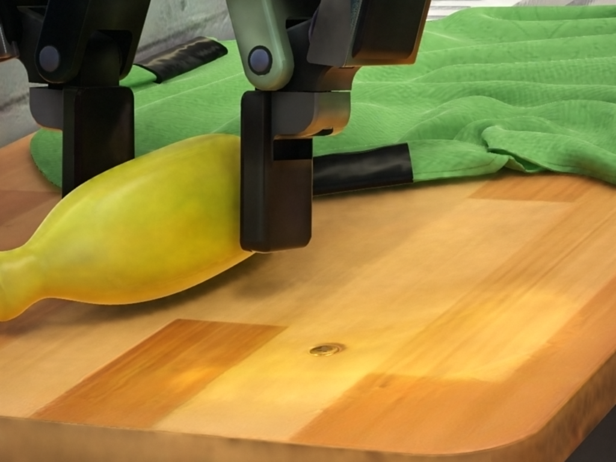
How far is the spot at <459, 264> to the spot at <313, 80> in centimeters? 6.3
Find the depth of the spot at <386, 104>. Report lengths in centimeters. 71.6
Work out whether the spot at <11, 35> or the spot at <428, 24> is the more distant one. spot at <428, 24>
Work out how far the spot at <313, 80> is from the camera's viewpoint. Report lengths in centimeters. 52.4
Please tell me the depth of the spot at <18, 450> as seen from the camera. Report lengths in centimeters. 47.9
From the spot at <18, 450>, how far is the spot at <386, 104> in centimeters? 26.6
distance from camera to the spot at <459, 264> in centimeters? 55.4
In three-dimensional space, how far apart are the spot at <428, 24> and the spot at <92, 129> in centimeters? 29.8
